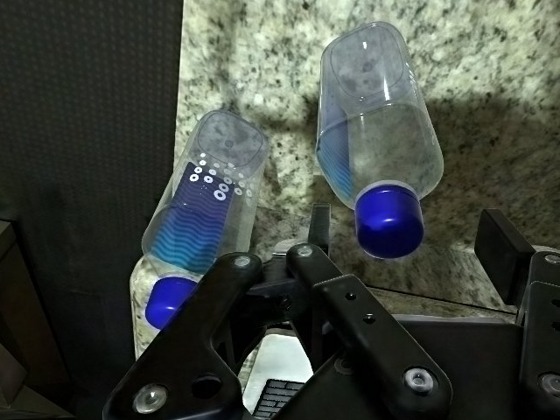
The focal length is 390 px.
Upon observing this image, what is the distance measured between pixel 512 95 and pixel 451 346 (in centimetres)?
28.8

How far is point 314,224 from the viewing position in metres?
0.14

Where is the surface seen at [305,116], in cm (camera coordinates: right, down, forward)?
(2.5, -8.0, 33.4)

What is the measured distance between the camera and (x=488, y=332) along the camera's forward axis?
8.7cm

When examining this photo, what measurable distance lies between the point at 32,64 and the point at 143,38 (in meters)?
0.37

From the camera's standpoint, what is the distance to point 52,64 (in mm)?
1290

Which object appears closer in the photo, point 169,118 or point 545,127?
point 545,127

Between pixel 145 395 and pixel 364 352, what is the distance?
0.138ft

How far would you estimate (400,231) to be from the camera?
0.529 ft

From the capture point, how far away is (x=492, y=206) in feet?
1.25

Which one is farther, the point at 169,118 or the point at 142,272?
the point at 169,118

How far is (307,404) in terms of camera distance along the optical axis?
2.96 inches

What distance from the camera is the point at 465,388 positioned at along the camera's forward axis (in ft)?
0.24

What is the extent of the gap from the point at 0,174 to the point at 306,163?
166.9 cm

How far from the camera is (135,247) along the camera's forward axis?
1.90 m

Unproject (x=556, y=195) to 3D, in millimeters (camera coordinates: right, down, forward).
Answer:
(282, -15, 361)

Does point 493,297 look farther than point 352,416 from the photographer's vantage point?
Yes
